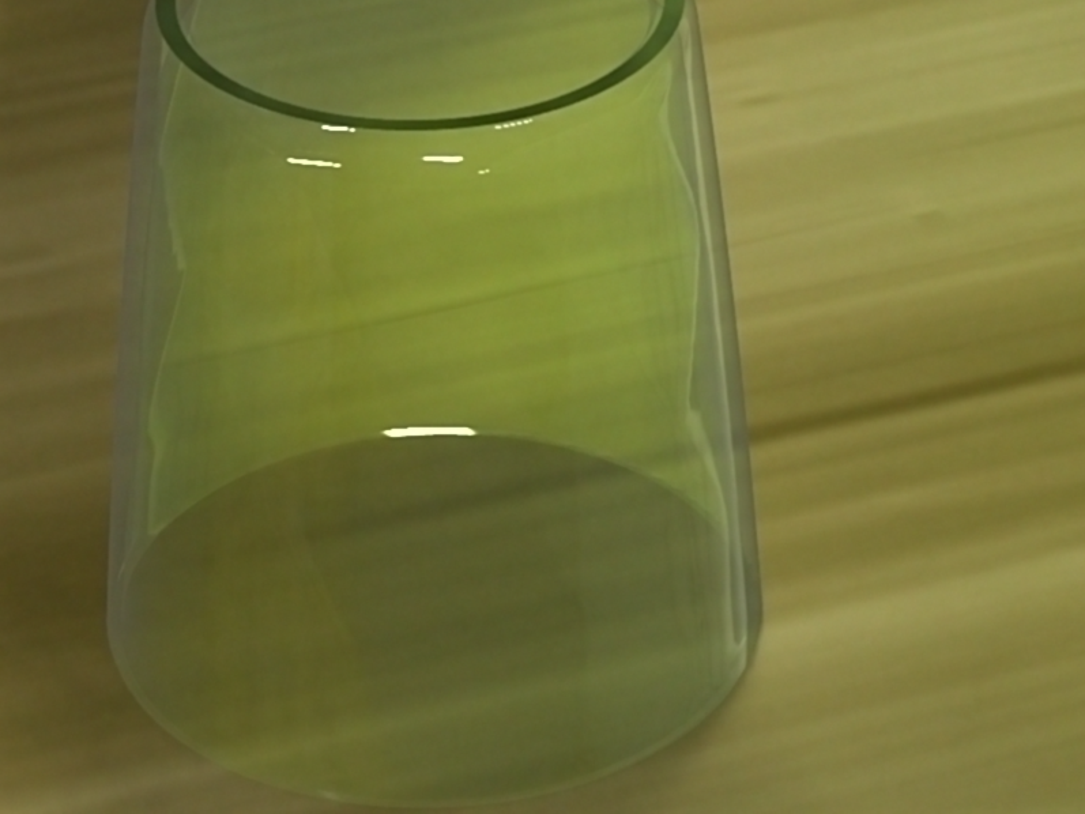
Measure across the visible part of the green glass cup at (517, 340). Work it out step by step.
True size ≈ 6.4 cm
Edge pixels: (119, 340), (737, 340)
Size in the image = 737 - 119 = 618 px
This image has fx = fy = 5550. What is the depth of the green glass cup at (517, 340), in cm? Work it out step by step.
Depth = focal length * true size / size in the image = 5550 * 6.4 / 618 = 57.5 cm
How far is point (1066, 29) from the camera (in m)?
0.72
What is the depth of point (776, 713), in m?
0.59
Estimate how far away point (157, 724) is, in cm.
59.0
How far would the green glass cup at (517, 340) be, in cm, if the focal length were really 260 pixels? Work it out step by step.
Depth = focal length * true size / size in the image = 260 * 6.4 / 618 = 2.7 cm
